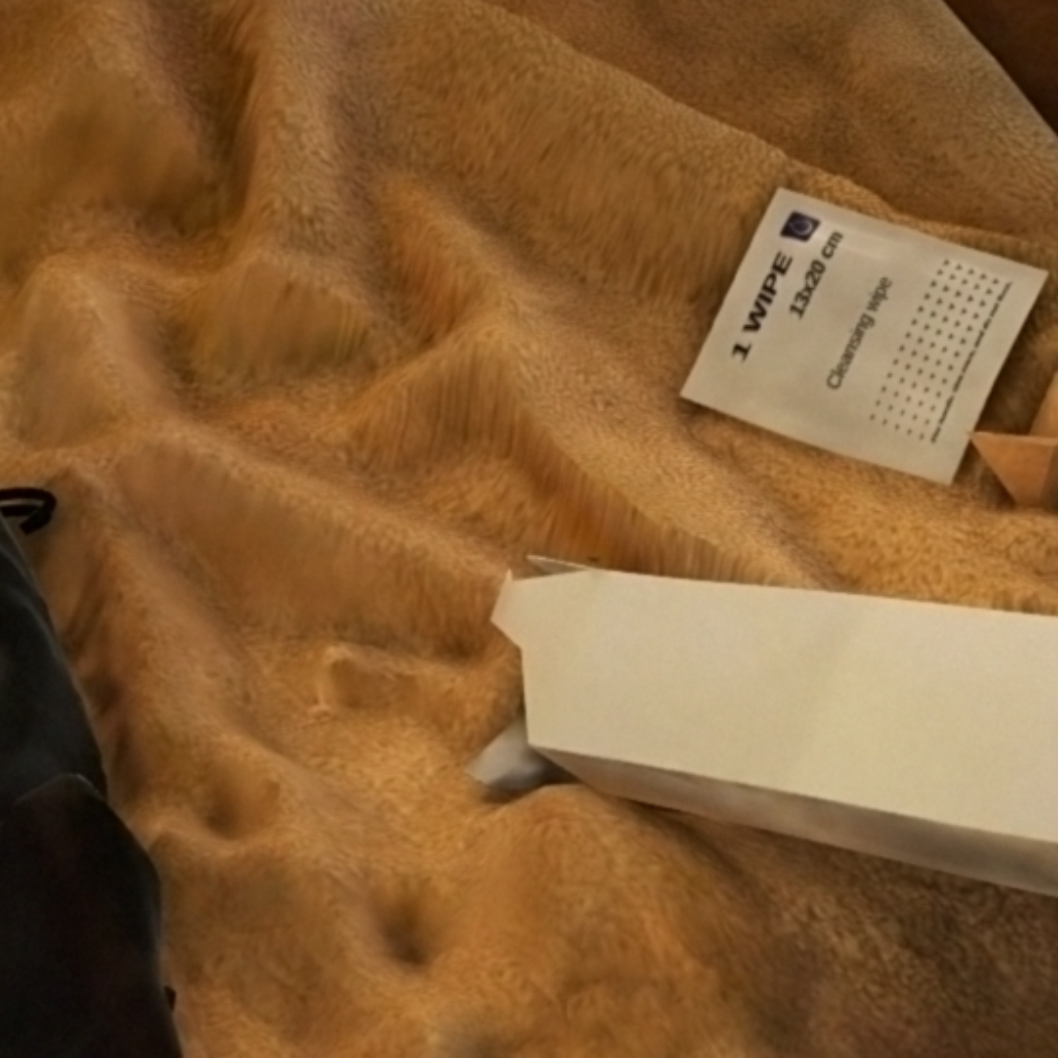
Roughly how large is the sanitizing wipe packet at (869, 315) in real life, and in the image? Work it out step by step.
Physical size ≈ 6.4 cm
Edge pixels: (825, 449), (900, 224)
Apparent size = sqrt((900 - 825)^2 + (449 - 224)^2) = 237 px
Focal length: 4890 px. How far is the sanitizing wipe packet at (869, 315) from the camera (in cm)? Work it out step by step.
Depth = focal length * physical size / apparent size = 4890 * 6.4 / 237 = 132.1 cm
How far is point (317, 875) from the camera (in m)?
1.139
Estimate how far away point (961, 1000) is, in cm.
111.5
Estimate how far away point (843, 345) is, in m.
1.266
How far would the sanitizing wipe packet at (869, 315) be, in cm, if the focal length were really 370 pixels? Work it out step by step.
Depth = focal length * physical size / apparent size = 370 * 6.4 / 237 = 10.0 cm
